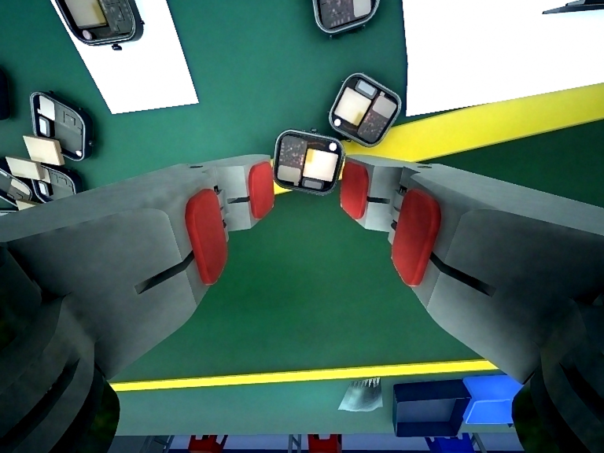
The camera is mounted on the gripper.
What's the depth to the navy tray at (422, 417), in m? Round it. Approximately 0.46 metres
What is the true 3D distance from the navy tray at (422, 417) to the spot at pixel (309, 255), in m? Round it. Approximately 0.53 metres
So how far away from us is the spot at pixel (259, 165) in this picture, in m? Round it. Approximately 0.11 metres
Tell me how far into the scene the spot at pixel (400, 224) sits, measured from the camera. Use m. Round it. Approximately 0.07 metres
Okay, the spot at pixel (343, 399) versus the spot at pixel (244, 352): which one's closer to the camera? The spot at pixel (244, 352)
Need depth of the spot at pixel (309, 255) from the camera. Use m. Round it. Approximately 0.23 metres
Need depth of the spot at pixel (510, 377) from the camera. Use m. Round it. Approximately 0.34 metres
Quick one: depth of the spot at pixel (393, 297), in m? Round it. Approximately 0.26 metres
